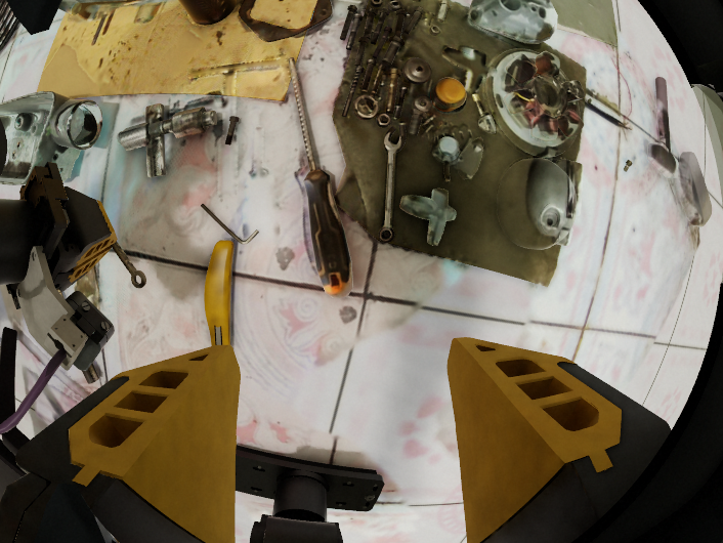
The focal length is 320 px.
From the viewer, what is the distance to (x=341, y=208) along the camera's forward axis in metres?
0.293

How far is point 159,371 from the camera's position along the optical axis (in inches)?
2.72

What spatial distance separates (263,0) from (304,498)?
0.528 m

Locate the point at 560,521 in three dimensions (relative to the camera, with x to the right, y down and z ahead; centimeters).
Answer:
(3.2, 4.0, 3.4)

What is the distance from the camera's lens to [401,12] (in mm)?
250

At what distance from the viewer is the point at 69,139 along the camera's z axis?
0.198m

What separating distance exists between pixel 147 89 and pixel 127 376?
0.325 meters

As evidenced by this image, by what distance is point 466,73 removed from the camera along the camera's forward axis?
0.277 m

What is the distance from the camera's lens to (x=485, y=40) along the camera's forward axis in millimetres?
271

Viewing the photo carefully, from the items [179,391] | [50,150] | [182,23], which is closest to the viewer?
[179,391]

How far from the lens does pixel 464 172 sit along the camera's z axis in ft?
0.964

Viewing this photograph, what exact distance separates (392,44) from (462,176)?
147mm

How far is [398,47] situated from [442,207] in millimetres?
163

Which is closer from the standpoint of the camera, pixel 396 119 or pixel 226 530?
pixel 226 530

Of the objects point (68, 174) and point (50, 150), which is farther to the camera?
point (68, 174)

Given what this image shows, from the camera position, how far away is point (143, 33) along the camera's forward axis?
0.755 ft

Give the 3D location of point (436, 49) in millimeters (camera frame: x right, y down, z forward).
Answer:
(77, -225, 270)
